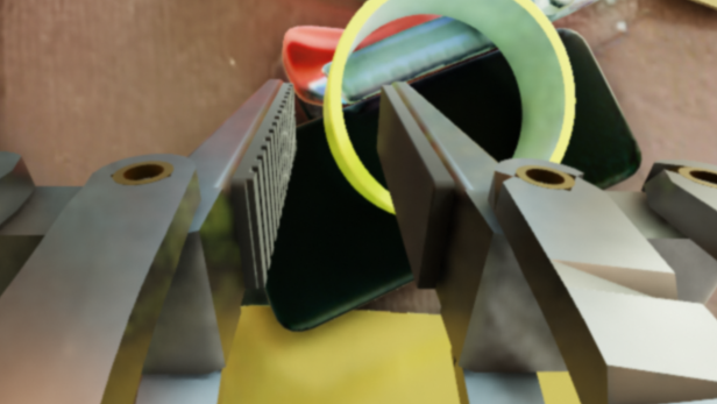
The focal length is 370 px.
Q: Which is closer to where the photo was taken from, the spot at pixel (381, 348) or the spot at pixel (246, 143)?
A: The spot at pixel (246, 143).
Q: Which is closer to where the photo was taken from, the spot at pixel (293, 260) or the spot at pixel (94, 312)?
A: The spot at pixel (94, 312).
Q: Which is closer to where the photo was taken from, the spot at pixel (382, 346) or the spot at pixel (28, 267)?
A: The spot at pixel (28, 267).
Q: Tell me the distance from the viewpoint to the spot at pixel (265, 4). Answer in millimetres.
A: 156 mm.
